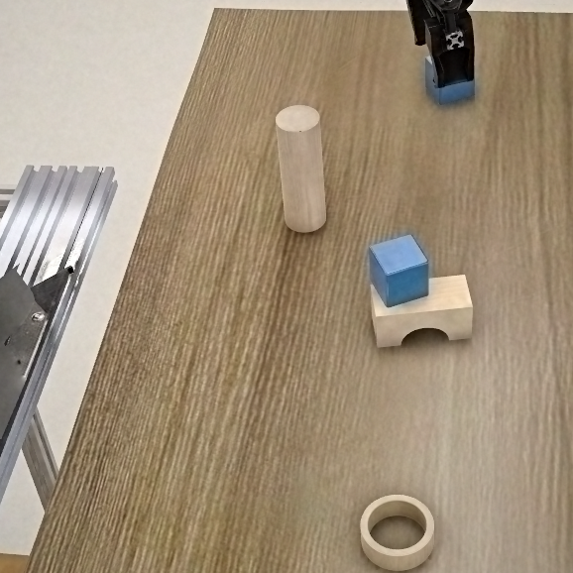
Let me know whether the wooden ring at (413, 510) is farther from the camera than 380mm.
Yep
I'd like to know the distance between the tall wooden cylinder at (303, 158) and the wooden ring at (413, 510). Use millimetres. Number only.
262
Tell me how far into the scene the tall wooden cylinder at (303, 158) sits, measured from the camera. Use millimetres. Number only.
842
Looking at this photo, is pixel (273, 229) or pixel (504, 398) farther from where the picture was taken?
pixel (273, 229)
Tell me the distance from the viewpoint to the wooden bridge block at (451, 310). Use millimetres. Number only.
784
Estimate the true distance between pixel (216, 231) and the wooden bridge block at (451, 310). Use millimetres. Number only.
199
